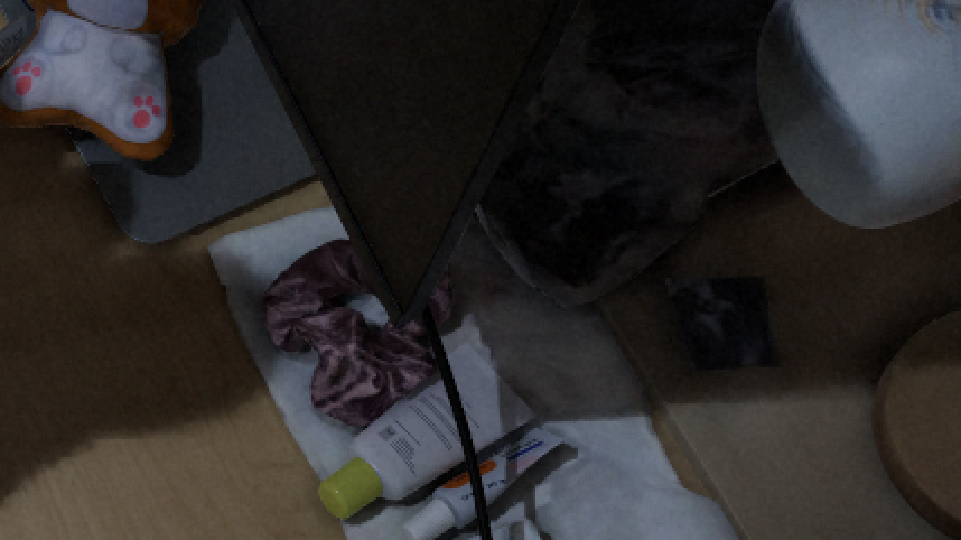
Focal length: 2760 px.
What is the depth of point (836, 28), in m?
1.216
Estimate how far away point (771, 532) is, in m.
1.419
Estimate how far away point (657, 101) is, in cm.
148.9
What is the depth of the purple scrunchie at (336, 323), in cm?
145.3
